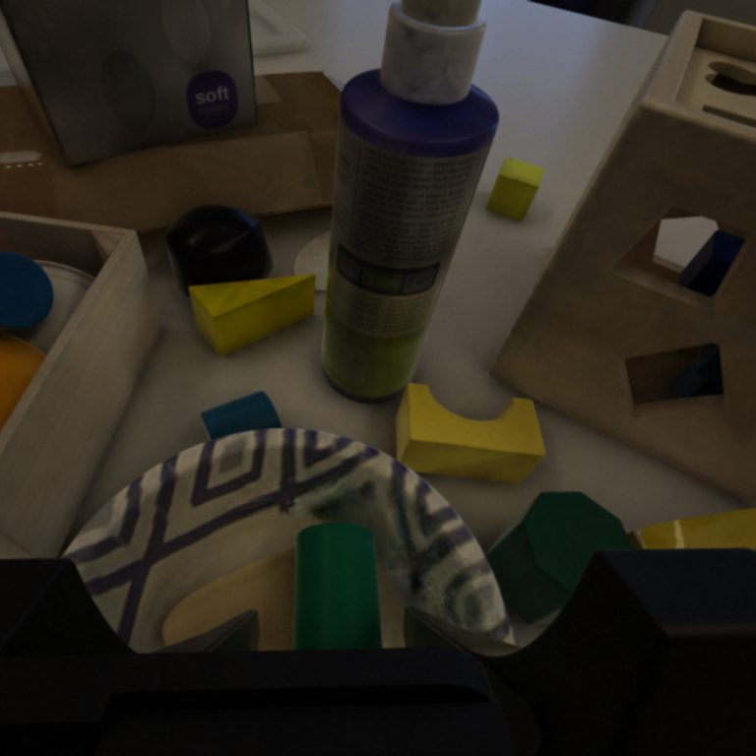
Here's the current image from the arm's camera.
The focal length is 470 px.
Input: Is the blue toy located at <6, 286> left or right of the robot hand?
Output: left
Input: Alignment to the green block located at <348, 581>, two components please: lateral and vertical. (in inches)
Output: right by 0.2 inches; up by 0.3 inches
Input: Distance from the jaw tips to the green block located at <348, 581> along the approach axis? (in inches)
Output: 0.3 inches
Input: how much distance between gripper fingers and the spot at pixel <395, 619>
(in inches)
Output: 1.6 inches
